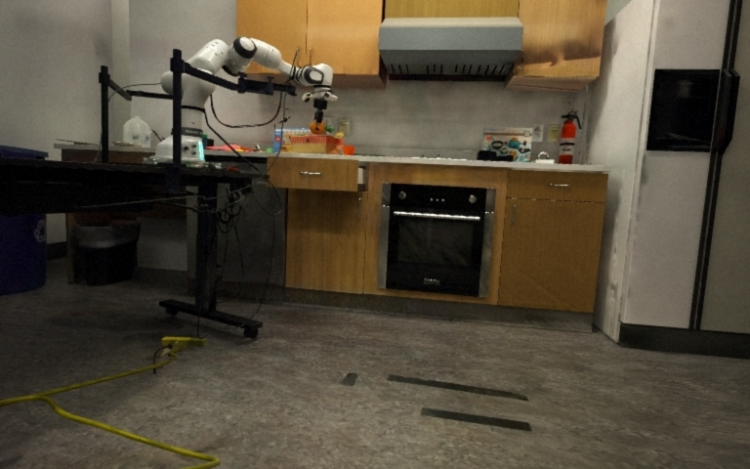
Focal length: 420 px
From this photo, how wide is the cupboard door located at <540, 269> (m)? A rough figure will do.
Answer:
About 0.5 m
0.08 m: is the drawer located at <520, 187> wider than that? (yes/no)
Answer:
Yes
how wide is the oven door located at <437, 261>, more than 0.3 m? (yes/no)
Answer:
Yes
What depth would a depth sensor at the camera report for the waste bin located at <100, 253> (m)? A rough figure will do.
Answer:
About 2.6 m
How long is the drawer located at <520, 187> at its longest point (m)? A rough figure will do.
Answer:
About 0.5 m
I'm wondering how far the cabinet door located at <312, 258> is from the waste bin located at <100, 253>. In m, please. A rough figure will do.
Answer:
About 1.4 m
